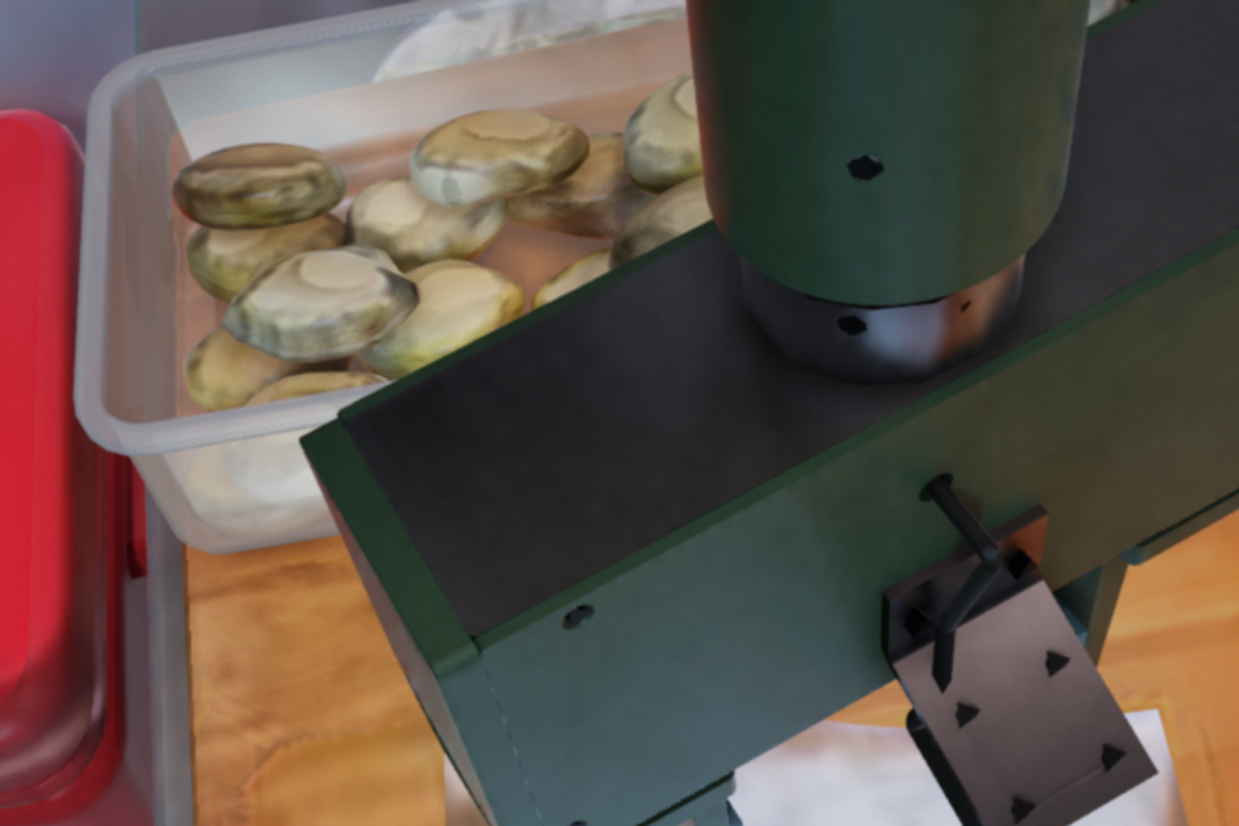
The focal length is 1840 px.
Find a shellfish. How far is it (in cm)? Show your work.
Location: (304, 301)
Edges: (221, 322), (419, 288)
Size in pixels = sqrt((419 - 221)**2 + (322 - 288)**2) = 201 px
Actual size ~ 6.3 cm
Depth = focal length * actual size / size in pixels = 1840 * 6.3 / 201 = 57.7 cm
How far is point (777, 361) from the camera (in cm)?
23.8
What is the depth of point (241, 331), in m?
0.57
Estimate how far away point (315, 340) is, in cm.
56.6
